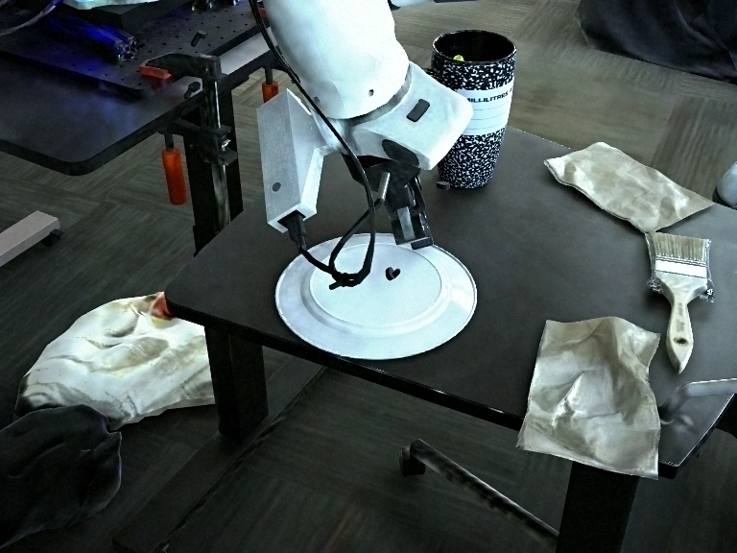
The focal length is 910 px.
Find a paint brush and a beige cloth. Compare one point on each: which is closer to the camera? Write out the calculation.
Paint brush: at (674, 257), depth ≈ 88.7 cm
Beige cloth: at (583, 400), depth ≈ 74.4 cm
Depths: 74.4 < 88.7
Closer: beige cloth
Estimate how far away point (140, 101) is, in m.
1.03
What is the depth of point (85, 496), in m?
1.44
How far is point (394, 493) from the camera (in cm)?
155.6
